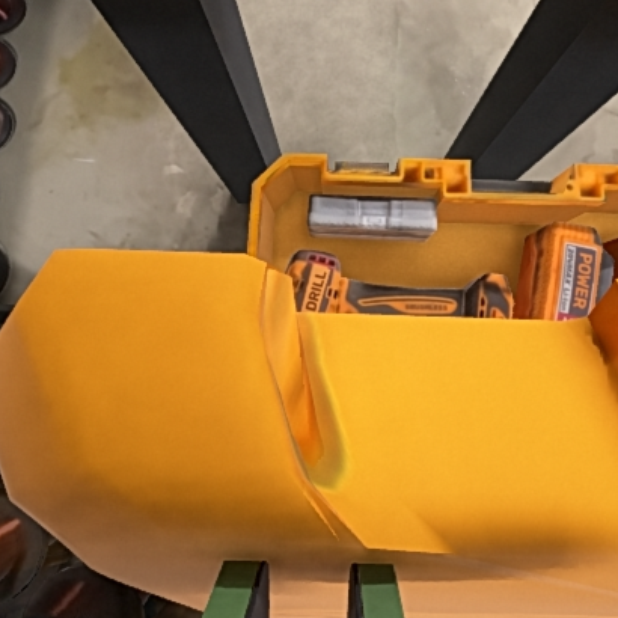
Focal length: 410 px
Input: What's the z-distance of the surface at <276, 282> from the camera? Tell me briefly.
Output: Looks like 7.9 cm.
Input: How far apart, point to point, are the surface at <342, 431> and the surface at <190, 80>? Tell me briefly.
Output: approx 71.1 cm
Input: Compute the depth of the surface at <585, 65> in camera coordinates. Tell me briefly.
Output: Around 53.5 cm.
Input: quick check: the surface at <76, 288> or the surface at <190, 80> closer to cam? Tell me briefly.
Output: Going with the surface at <76, 288>.
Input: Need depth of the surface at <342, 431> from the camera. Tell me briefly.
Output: I'd say 7.8 cm.
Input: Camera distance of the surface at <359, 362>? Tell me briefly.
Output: Its depth is about 8.2 cm.
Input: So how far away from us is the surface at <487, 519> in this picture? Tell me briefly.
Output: Looks like 7.5 cm.
